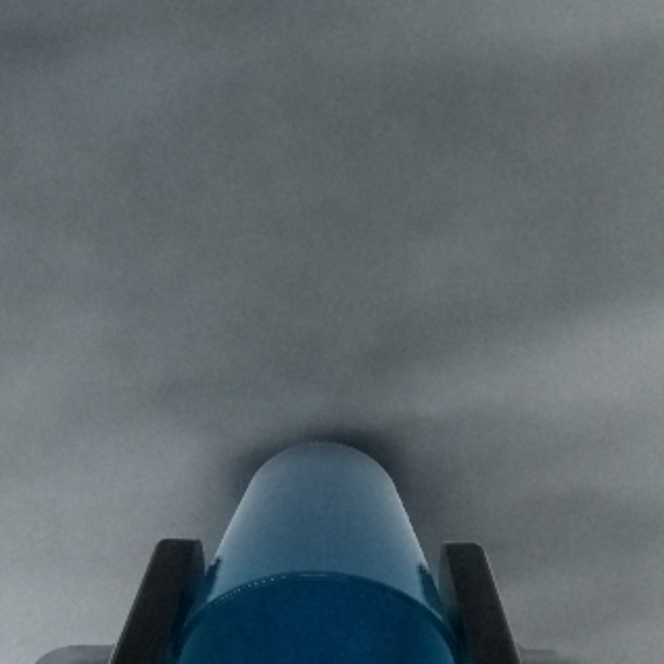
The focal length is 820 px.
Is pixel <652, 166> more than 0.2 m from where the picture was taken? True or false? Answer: False.
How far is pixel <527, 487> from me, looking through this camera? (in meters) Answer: 0.155 m.
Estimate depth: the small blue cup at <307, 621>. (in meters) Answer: 0.145 m.
